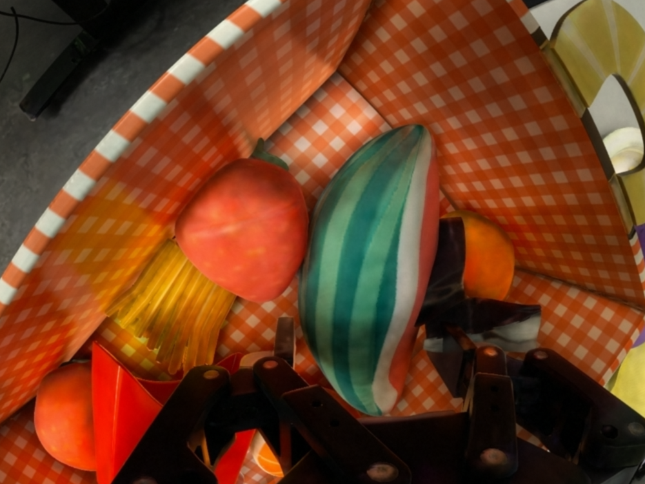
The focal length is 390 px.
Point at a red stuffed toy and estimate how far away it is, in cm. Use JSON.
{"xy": [228, 217], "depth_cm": 11.9}
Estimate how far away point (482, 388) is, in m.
0.091
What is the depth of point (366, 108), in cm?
16.2
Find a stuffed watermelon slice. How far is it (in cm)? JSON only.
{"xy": [380, 182], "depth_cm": 11.9}
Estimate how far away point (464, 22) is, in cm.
9.0
